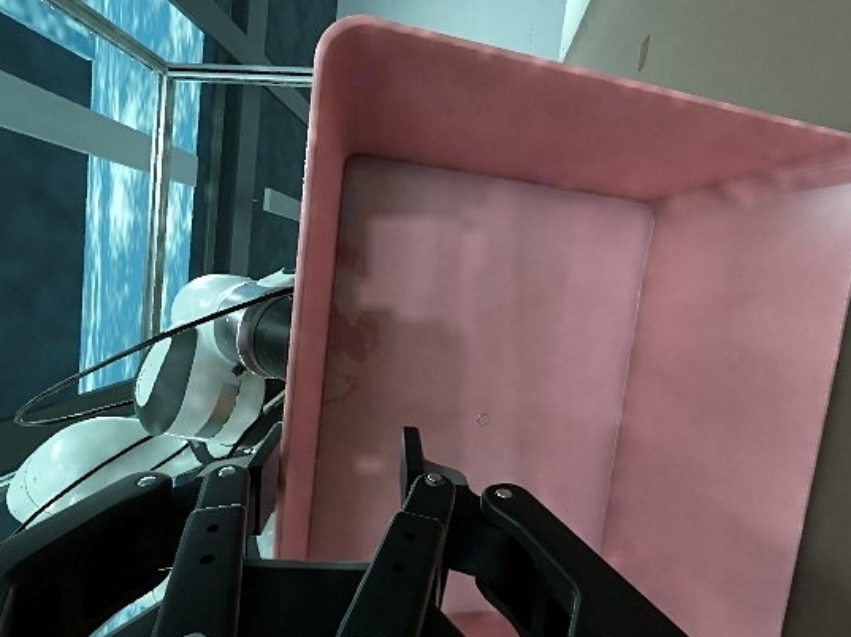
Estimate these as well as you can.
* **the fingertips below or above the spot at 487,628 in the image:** Above
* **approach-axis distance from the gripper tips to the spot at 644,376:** 10cm
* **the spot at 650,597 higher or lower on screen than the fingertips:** Lower
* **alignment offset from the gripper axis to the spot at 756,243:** Right 21cm, then up 8cm
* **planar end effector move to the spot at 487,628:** Right 8cm, then down 17cm
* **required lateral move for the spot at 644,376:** Right
